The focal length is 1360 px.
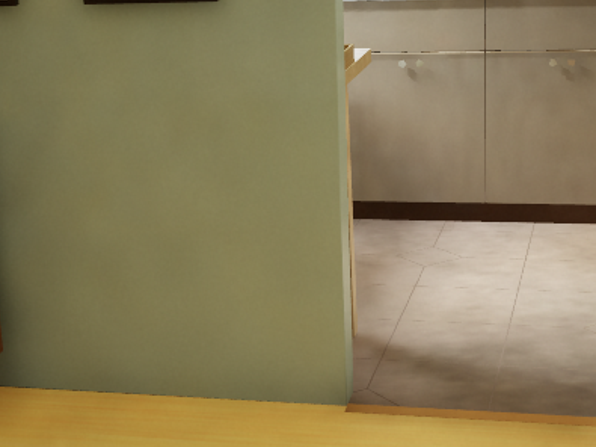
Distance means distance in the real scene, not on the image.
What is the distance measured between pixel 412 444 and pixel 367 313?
1.055m

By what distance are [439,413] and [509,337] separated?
640 mm

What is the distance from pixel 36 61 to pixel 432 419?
1487 millimetres

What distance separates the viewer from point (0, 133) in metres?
3.893

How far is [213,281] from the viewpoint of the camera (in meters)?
3.869

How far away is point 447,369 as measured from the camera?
4122 mm

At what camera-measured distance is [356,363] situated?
4196 millimetres

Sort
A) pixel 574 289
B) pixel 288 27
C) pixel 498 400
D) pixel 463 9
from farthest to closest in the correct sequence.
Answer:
pixel 463 9 > pixel 574 289 > pixel 498 400 > pixel 288 27

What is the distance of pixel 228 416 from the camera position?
384.2 centimetres

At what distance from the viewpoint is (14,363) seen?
4.089m

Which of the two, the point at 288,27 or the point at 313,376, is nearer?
the point at 288,27

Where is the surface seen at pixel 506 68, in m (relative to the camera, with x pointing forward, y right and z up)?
(5.453, 0.828, 0.615)

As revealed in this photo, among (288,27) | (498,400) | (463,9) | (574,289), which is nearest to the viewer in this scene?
(288,27)

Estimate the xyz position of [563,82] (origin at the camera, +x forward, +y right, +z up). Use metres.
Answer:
(5.419, 1.047, 0.557)

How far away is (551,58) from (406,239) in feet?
2.990

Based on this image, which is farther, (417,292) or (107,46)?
(417,292)

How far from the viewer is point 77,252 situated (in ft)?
12.928

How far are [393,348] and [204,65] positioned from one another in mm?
1162

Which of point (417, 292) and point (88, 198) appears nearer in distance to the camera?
point (88, 198)

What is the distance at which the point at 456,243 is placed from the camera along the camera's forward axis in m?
5.381

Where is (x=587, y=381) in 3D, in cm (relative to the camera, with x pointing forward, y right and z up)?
(399.3, 84.2, -45.9)

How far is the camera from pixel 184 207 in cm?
382.7

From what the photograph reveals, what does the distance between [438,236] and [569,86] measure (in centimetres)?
78.2
